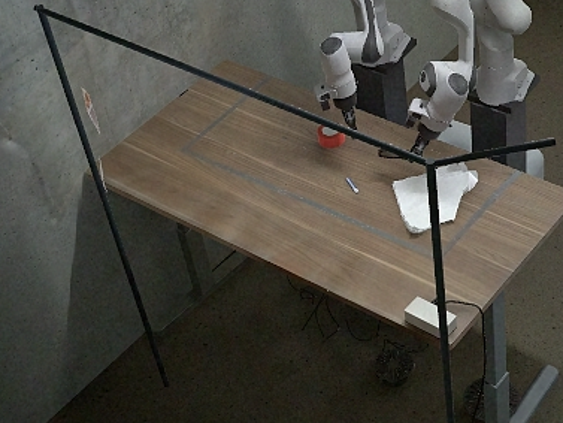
Input: Give me the depth of the round ribbed disc at 397,368.
Output: 4.20 m
Input: How far does the camera sit from pixel 526,256?
Output: 3.42 m
Input: Is pixel 517,260 less than 1 m from the camera? Answer yes or no.
Output: No
